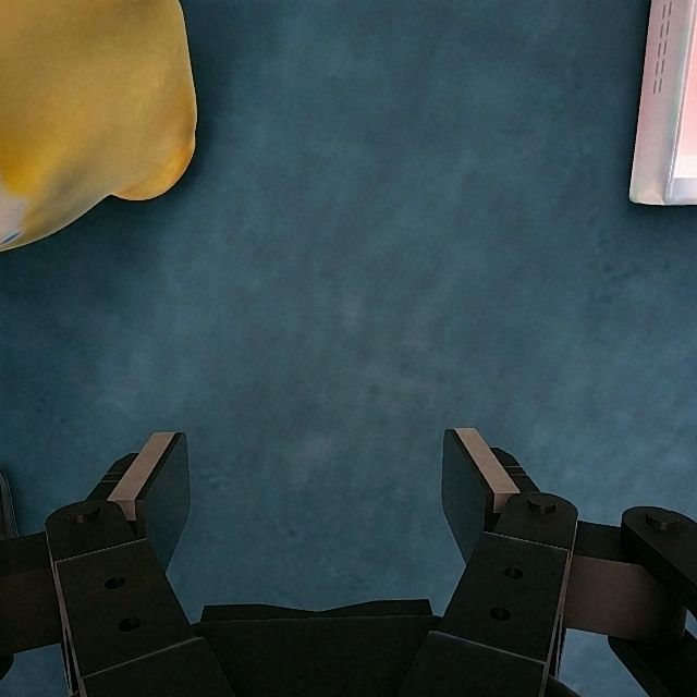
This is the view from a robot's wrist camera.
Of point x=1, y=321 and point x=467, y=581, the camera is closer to point x=467, y=581.
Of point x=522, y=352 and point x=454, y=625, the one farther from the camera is point x=522, y=352.
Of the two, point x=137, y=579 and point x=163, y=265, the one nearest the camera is point x=137, y=579.
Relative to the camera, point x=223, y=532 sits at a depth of 9.1 inches.
